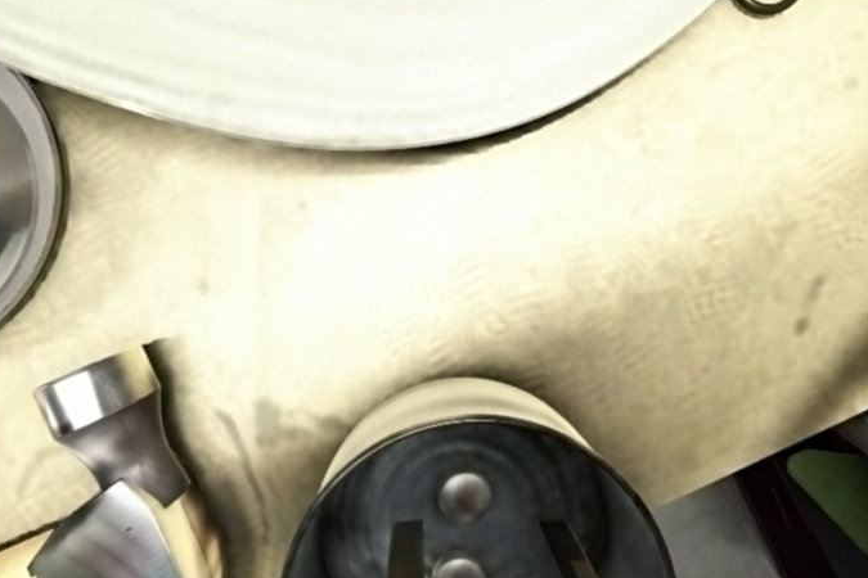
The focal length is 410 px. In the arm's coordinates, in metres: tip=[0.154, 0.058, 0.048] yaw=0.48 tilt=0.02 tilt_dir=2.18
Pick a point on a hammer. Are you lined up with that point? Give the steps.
Hammer: pixel (134, 564)
Going straight down, the gripper lands at: (460, 470)
Offset right in the picture: about -0.081 m
Offset up in the picture: about -0.015 m
Picture right, in the arm's axes = (cos(yaw), sin(yaw)) = (cos(0.48), sin(0.48)) = (0.887, 0.462)
Picture up, in the arm's axes = (-sin(yaw), cos(yaw)) = (-0.462, 0.887)
Move = offset right * picture right + offset up * picture up = -0.081 * (0.887, 0.462) + (-0.015) * (-0.462, 0.887) = (-0.065, -0.051) m
Goal = tip + move = (0.154, 0.058) + (-0.065, -0.051) = (0.089, 0.007) m
Distance to move = sqrt((-0.065)^2 + (-0.051)^2) = 0.083 m
Lined up (within 0.02 m)? 0.083 >= 0.02, so no
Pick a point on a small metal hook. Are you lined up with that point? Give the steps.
Small metal hook: pixel (777, 8)
Going straight down, the gripper lands at: (460, 470)
Offset right in the picture: about 0.093 m
Offset up in the picture: about 0.132 m
Picture right, in the arm's axes = (cos(yaw), sin(yaw)) = (cos(0.48), sin(0.48)) = (0.887, 0.462)
Picture up, in the arm's axes = (-sin(yaw), cos(yaw)) = (-0.462, 0.887)
Move = offset right * picture right + offset up * picture up = 0.093 * (0.887, 0.462) + 0.132 * (-0.462, 0.887) = (0.022, 0.160) m
Goal = tip + move = (0.154, 0.058) + (0.022, 0.160) = (0.176, 0.218) m
Distance to move = sqrt(0.022^2 + 0.160^2) = 0.162 m
Lined up (within 0.02 m)? 0.162 >= 0.02, so no
